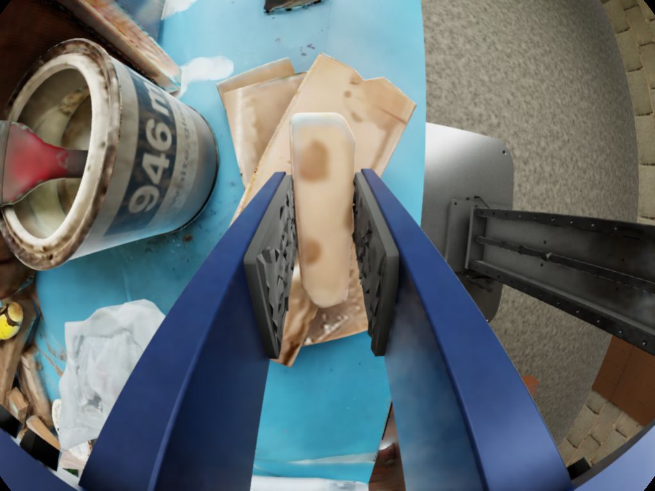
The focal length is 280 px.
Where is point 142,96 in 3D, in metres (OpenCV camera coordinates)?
(-0.081, -0.065, 0.089)

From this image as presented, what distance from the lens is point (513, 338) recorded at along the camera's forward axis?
1.11 meters

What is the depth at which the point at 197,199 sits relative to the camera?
17.2cm

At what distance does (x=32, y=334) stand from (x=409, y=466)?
1.412 feet

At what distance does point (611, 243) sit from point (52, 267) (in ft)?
1.74

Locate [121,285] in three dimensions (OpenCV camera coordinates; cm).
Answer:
(-18.3, 3.6, 19.7)

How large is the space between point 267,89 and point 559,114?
5.214 feet

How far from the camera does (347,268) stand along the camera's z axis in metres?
0.09

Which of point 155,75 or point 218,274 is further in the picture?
point 155,75

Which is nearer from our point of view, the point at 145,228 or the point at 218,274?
the point at 218,274

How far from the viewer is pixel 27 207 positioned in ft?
0.29

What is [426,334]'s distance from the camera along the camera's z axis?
0.093ft

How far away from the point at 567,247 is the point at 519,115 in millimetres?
986

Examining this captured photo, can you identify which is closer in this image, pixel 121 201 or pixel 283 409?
pixel 121 201

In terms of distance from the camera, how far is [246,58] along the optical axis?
0.18 meters

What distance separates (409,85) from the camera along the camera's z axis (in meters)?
0.18

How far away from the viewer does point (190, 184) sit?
15.1 centimetres
